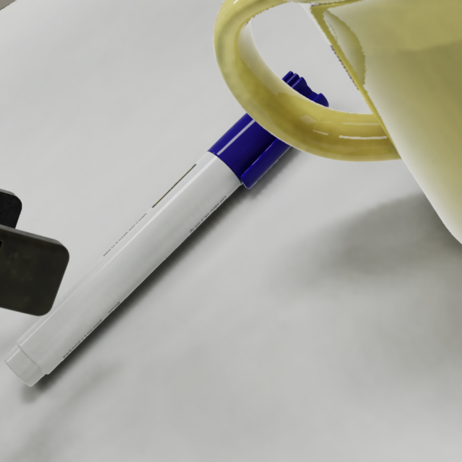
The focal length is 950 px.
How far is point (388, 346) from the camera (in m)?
0.221
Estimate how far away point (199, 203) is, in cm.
29.9
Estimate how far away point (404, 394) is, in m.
0.208
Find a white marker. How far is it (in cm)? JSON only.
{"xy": [109, 276], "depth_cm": 29.7}
